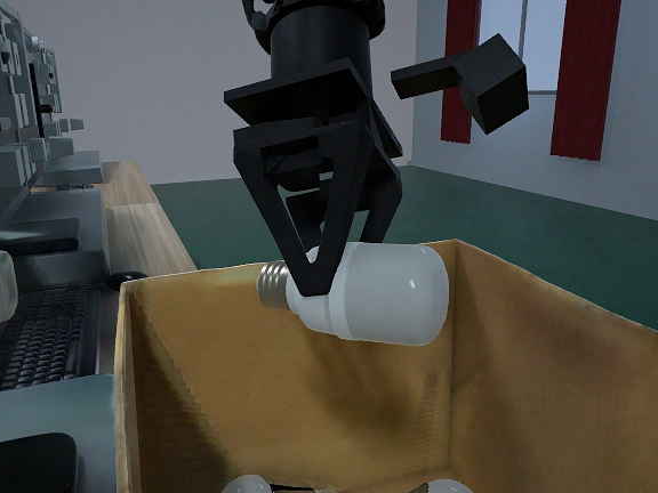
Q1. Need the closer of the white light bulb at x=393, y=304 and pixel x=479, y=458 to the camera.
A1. the white light bulb at x=393, y=304

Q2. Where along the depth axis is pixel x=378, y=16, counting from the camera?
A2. about 30.7 cm

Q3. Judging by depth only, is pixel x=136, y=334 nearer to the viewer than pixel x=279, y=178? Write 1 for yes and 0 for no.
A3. 0

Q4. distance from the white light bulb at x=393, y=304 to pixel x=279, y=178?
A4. about 8.4 cm

